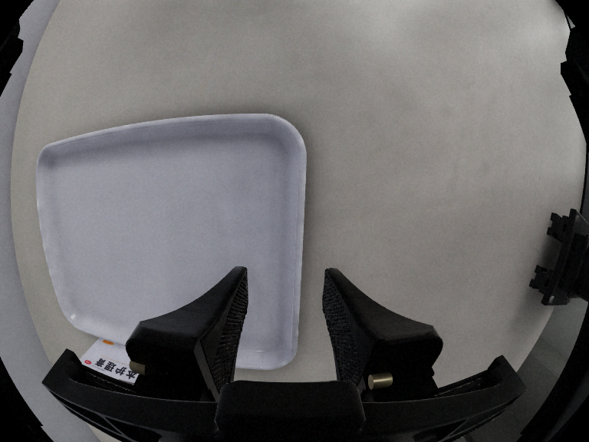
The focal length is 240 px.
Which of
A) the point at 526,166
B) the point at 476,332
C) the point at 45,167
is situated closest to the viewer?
the point at 45,167

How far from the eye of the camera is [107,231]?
0.505 feet

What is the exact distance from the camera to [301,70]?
0.141 metres

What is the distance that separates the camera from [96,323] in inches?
6.62

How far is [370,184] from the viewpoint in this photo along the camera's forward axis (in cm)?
16.0

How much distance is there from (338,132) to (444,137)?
0.090 metres

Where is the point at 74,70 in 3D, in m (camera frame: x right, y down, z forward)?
(-0.217, -0.148, 0.124)

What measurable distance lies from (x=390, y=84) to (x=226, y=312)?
178 mm

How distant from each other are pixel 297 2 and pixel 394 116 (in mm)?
119

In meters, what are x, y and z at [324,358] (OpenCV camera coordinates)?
(0.027, 0.127, 0.191)

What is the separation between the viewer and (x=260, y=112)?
14.7 centimetres

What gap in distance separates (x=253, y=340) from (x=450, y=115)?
0.248 m

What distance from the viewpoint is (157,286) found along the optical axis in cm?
16.5

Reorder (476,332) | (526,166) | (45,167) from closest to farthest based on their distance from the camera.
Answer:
(45,167)
(526,166)
(476,332)

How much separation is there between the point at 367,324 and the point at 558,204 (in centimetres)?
35.6

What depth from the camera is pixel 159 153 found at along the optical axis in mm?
144

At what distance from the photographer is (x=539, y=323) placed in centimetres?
21.5

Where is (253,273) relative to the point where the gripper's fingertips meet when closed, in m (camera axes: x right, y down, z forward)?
(-0.025, 0.005, 0.043)

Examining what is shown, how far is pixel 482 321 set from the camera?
0.196 meters

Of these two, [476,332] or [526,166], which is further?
[476,332]

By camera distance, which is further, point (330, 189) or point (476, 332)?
point (476, 332)

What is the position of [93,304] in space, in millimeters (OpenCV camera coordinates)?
(-205, 85, 168)

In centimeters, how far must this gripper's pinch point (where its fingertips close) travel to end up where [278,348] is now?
9.2

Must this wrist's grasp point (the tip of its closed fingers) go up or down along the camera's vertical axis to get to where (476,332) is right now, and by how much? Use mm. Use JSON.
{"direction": "down", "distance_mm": 100}

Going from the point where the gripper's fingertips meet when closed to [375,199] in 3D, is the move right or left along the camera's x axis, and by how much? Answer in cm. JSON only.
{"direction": "right", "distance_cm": 6.2}

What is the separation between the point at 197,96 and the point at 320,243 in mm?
139

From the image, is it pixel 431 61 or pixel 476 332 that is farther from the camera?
pixel 476 332
